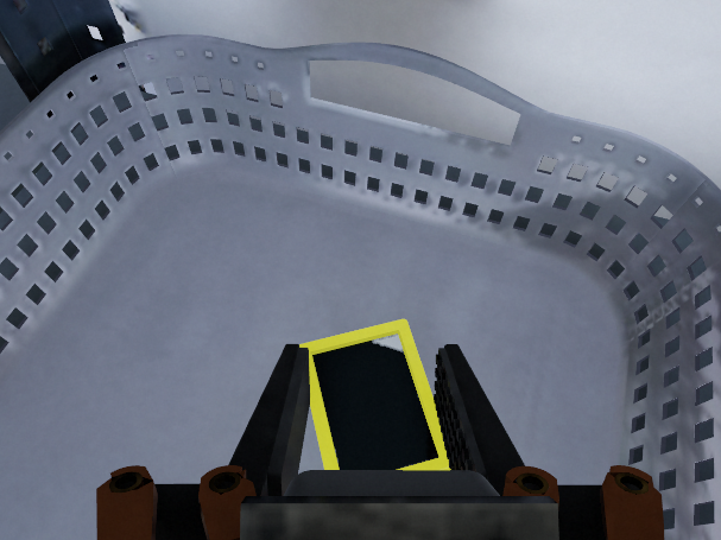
Let me know the depth of the grey basket at <271, 260>. Reply in plain English.
It's roughly 0.257 m from the lens.
How far does the camera sit from the surface at <284, 233>? Reply in plain English.
Somewhere near 0.265 m.
What's the range from the camera to the surface at <371, 115>? Reply in plain English.
Estimated at 0.233 m.
Can you estimate how far the grey basket at <271, 260> is from the surface at <327, 279>? Reply in plain English.
My estimate is 0.029 m.
the surface at <166, 521> or the surface at <327, 279> nearer to camera
Reply in plain English.
The surface at <166, 521>, by the look of it.
How much distance separates the camera from the surface at <621, 162>? Reply in plain English.
0.209 m or so.
